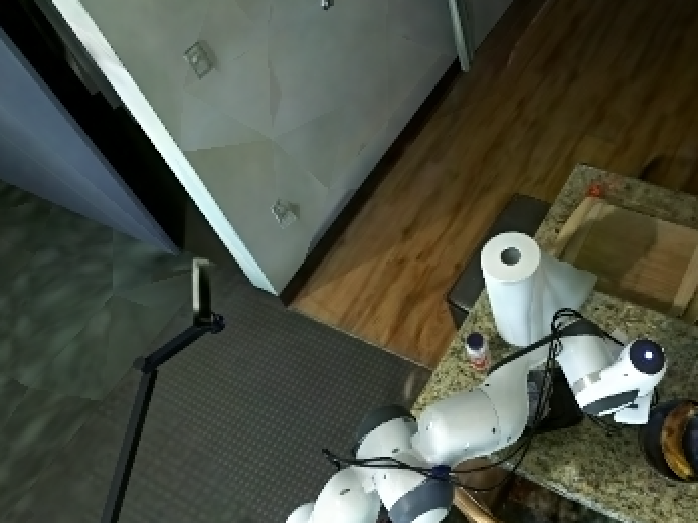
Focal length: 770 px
In camera coordinates, the spot at pixel [262, 435] has a depth of 3.01 m.
The straight-line distance between the spot at pixel [318, 461] and the spot at pixel [155, 111] is 1.34 m.
The Euclidean distance from the spot at pixel [262, 435] to the spot at pixel [282, 103] measures 1.24 m.
The spot at pixel [455, 413] is at a depth of 1.23 m.
The range from the camera to the spot at pixel [184, 163] is 2.65 m.
Of the spot at pixel [282, 103] and the spot at pixel [155, 111], the shallower in depth is the spot at pixel [155, 111].
